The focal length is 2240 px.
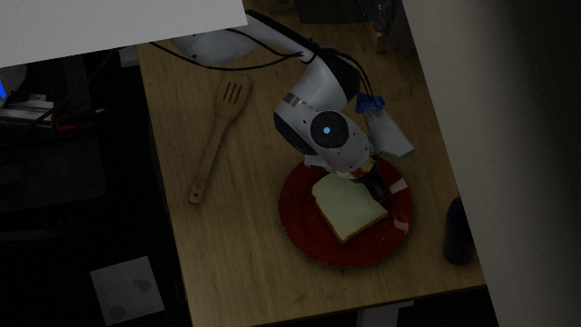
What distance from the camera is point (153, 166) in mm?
5262

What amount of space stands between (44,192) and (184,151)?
0.295 m

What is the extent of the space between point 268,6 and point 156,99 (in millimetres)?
303

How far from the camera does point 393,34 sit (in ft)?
14.202

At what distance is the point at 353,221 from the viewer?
4.263 meters

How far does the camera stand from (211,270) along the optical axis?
4.234 m

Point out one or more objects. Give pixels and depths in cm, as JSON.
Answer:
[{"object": "wooden spatula", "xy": [223, 118], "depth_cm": 438.4}]

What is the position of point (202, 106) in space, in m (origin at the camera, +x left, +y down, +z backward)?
(0.172, -0.112, -4.408)

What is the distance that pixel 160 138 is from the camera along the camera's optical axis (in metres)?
4.371

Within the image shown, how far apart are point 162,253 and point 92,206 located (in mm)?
206

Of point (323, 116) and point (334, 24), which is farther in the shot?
point (334, 24)

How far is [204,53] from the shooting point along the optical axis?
3.974 meters

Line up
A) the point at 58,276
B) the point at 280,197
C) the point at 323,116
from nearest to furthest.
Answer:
the point at 323,116 → the point at 280,197 → the point at 58,276

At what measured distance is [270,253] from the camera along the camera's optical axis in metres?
4.253

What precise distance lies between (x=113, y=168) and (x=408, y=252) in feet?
3.986

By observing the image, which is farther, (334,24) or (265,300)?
(334,24)

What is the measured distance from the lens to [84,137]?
4472mm

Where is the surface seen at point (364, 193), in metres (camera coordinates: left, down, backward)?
(-0.142, 0.058, -4.291)
